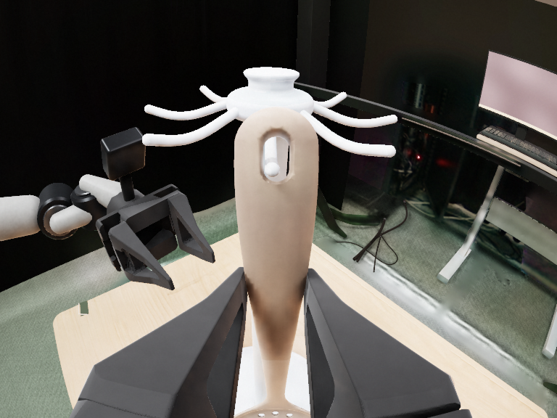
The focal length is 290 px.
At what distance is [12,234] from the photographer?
0.261m

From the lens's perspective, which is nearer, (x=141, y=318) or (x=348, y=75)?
(x=141, y=318)

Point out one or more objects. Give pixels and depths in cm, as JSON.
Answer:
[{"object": "white utensil stand", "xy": [281, 86], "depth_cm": 10.9}, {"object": "beige slotted skimmer", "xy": [289, 238], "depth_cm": 9.0}, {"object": "keyboard", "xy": [504, 138], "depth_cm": 101.9}]

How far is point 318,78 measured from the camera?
1358 mm

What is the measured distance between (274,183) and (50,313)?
1580 mm

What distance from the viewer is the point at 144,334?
45.0 centimetres

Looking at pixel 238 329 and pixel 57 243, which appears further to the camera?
pixel 57 243

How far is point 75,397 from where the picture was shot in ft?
1.057

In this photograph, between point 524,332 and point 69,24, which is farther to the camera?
point 524,332

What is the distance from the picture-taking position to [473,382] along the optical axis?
35.9cm

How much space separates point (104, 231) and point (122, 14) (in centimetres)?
107.7

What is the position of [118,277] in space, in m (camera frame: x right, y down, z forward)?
(-0.824, 0.353, 1.305)

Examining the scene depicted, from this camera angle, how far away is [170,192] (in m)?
0.311

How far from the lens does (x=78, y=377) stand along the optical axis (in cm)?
35.3

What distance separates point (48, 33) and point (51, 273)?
1.258 meters

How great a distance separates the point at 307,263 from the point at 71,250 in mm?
1463

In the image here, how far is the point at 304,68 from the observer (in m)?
1.311

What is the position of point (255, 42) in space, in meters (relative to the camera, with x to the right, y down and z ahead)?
(-0.113, -0.825, 1.267)
